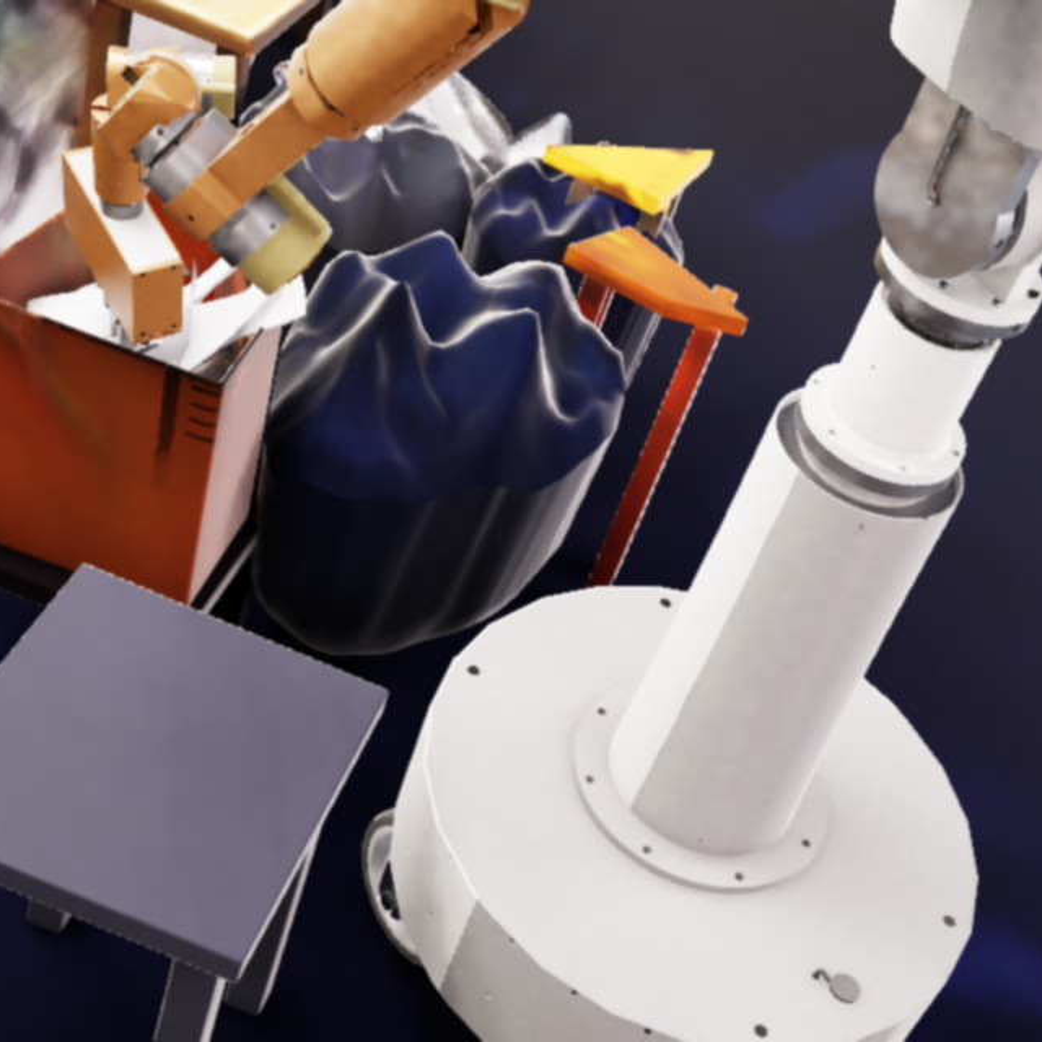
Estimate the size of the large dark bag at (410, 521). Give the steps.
Real size ≈ 43.6 cm
Edge pixels: (372, 654), (481, 276)
Apparent size = sqrt((481 - 372)^2 + (654 - 276)^2) = 393 px
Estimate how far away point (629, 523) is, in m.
2.213
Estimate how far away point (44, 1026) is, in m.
1.669
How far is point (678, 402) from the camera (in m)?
2.096
